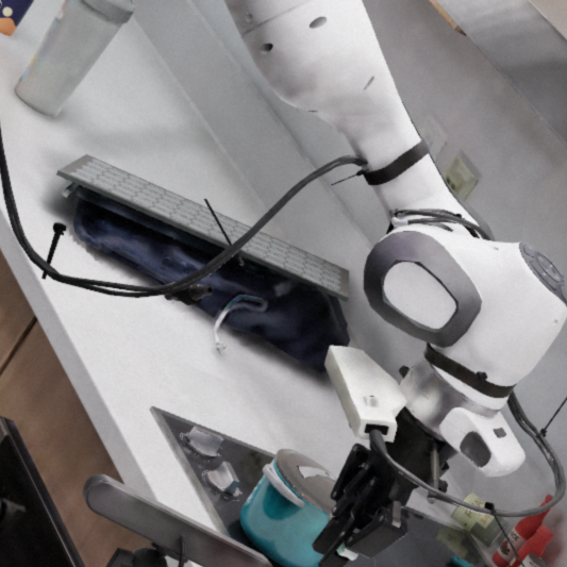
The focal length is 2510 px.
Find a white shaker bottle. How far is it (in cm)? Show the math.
Position in the image: (86, 26)
Opposite edges: (48, 29), (94, 64)
Apparent size = sqrt((94 - 48)^2 + (64 - 29)^2) = 58 px
Real size: about 7.8 cm
Distance = focal length * real size / apparent size = 2510 * 7.8 / 58 = 337.6 cm
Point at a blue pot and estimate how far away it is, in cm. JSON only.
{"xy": [287, 527], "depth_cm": 262.6}
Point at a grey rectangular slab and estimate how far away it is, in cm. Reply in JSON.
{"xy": [193, 217], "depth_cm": 326.8}
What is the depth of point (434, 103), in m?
3.540
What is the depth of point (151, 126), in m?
3.747
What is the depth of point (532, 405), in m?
3.201
